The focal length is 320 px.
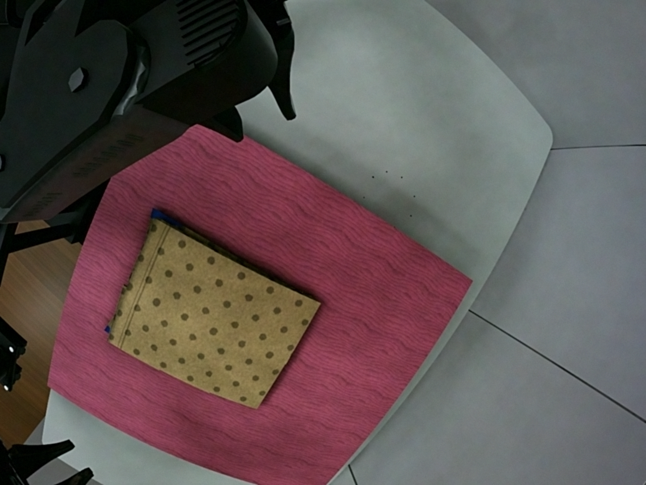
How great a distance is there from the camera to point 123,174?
1.006ft

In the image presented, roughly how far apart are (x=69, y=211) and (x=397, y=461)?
3.556 ft

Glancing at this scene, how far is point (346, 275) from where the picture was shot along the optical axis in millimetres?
375

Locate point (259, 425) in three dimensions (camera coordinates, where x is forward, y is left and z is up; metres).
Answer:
(0.385, 0.087, -0.252)

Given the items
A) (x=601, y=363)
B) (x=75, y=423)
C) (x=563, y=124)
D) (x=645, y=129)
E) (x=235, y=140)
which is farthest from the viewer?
(x=563, y=124)

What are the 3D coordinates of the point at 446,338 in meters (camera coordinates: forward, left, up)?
(0.537, -0.227, -0.176)

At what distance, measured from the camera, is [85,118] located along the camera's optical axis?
0.171 ft

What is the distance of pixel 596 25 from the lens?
30.1 centimetres

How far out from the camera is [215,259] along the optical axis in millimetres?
321

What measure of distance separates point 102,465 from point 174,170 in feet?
2.11

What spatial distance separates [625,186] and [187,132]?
2.152 ft

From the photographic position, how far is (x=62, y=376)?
1.047 feet

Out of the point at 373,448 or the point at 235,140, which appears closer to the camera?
the point at 235,140

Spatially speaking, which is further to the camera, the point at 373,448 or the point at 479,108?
the point at 373,448

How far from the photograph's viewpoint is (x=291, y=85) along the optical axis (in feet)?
1.38

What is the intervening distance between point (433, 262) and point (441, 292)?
0.04 metres

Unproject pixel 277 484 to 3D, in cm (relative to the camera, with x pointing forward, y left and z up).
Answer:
(40.9, 7.3, -38.9)

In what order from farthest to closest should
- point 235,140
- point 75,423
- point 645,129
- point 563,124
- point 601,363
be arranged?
point 563,124 → point 75,423 → point 645,129 → point 601,363 → point 235,140

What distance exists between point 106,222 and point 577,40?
777mm

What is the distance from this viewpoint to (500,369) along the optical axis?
430 mm

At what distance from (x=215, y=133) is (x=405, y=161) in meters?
0.29

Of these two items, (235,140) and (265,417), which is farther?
(265,417)

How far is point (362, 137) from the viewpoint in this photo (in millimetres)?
452
